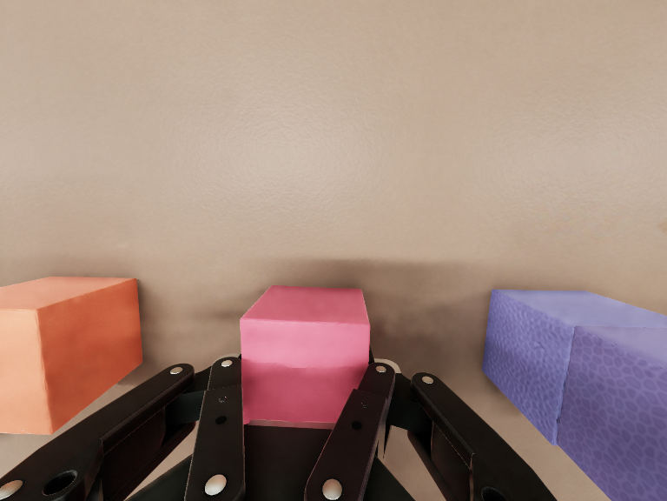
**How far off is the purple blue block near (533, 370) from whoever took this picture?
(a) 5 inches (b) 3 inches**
(a)

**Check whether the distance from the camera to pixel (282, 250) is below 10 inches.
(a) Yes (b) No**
(a)

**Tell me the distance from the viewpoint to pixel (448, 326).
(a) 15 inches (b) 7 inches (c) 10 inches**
(b)

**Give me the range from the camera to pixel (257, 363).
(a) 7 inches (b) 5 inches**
(b)

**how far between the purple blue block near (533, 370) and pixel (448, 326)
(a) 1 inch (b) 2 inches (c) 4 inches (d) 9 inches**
(b)

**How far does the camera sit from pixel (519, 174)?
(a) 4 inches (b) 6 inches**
(b)

